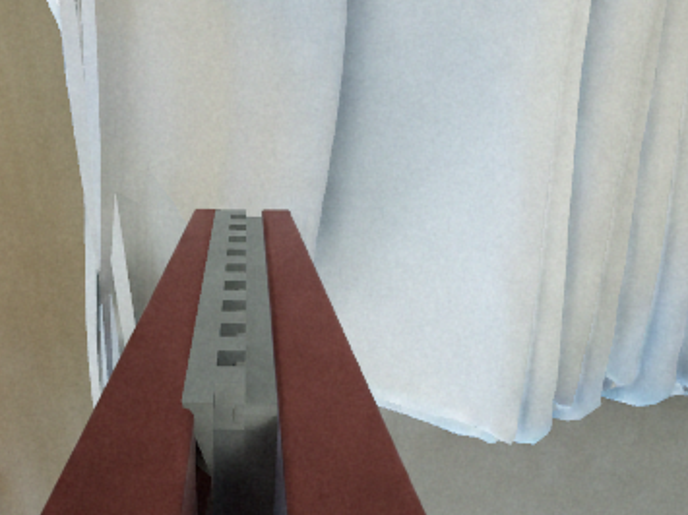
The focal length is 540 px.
How far back from the spot at (88, 258) is the folded white towel at (421, 242) along the optical axis, in centimetres? -> 5.2
I want to know how far the folded white towel at (421, 242) is from the spot at (274, 121). (in centimetres) -> 5.4
ok so the spot at (549, 297) and the spot at (138, 78), which one is further away from the camera in this shot -> spot at (549, 297)
What's the range from the camera to the spot at (287, 80), in centimetres? -> 11.8
I want to know how far the spot at (10, 175) is from the camera. (in centimetres) -> 39.5
Need to know if the spot at (274, 121) is further from the camera than the spot at (657, 302). Return a boolean. -> false
